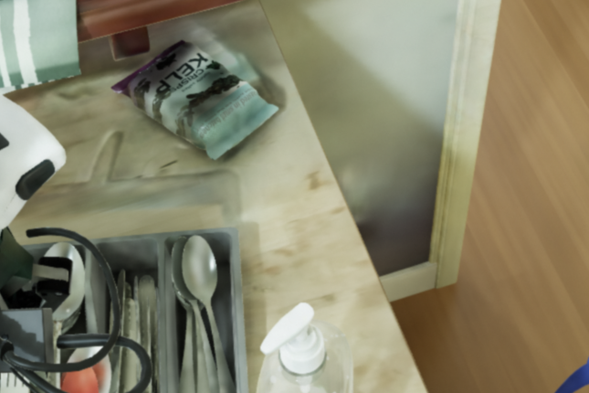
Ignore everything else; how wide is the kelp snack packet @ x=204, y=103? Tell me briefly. 8.4 centimetres or so.
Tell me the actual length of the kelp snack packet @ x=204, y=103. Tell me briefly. 12.4 centimetres.
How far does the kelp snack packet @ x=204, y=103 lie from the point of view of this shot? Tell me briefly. About 113.3 centimetres from the camera.
